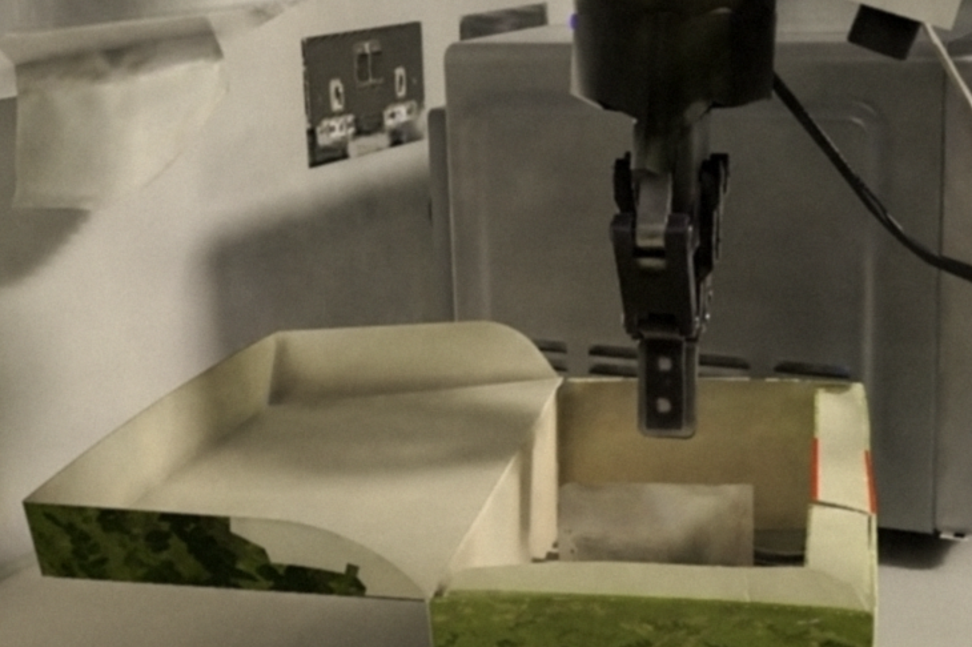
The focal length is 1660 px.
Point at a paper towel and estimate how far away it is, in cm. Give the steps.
Location: (67, 124)
Opposite edges: (107, 49), (128, 201)
Apparent span = sqrt((128 - 107)**2 + (201 - 49)**2) = 153 px
Actual span ~ 7.6 cm
Distance from the camera = focal length * actual span / apparent span = 1660 * 7.6 / 153 = 82.5 cm
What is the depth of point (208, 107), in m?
0.857
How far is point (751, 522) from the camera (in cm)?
64.6
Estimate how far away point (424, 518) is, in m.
0.577
